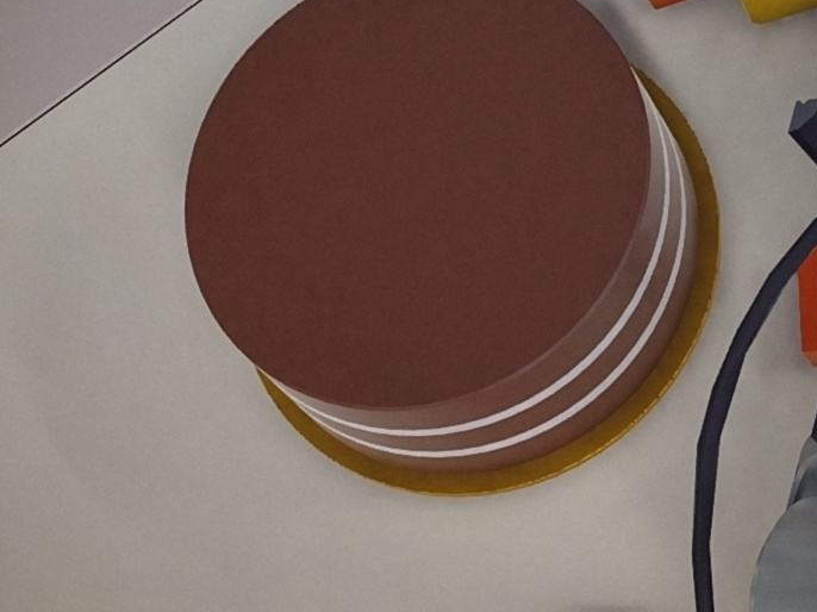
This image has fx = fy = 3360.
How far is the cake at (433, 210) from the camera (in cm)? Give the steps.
Real size: about 15.9 cm
Endpoints: (266, 28), (633, 427)
Size in the image = sqrt((633 - 266)^2 + (427 - 28)^2) = 542 px
Distance from the camera = focal length * real size / size in the image = 3360 * 15.9 / 542 = 98.6 cm
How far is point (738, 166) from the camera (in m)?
1.009
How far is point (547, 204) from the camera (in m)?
0.946
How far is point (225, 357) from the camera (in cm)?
103.6
